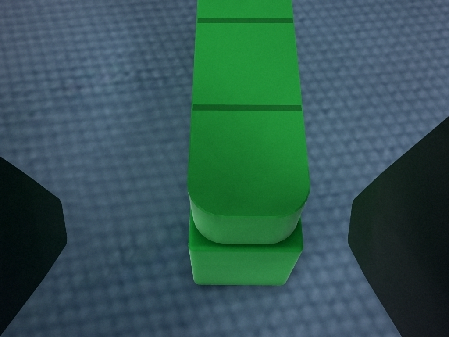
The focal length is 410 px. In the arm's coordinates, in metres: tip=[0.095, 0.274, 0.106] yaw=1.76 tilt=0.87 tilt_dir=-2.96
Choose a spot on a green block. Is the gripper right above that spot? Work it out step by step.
Green block: pixel (231, 64)
Spot straight below the gripper: (208, 240)
Error right in the image: about 0.006 m
Error up in the image: about 0.045 m
Image right, in the arm's axes = (cos(yaw), sin(yaw)) = (cos(1.76), sin(1.76)) = (-0.188, 0.982)
Image up, in the arm's axes = (-sin(yaw), cos(yaw)) = (-0.982, -0.188)
Move = error right * image right + error up * image up = 0.006 * (-0.188, 0.982) + 0.045 * (-0.982, -0.188) = (-0.045, -0.003) m
Goal = tip + move = (0.095, 0.274) + (-0.045, -0.003) = (0.050, 0.271) m
Distance to move = sqrt((-0.045)^2 + (-0.003)^2) = 0.045 m
Lined up (within 0.02 m)? 0.045 >= 0.02, so no
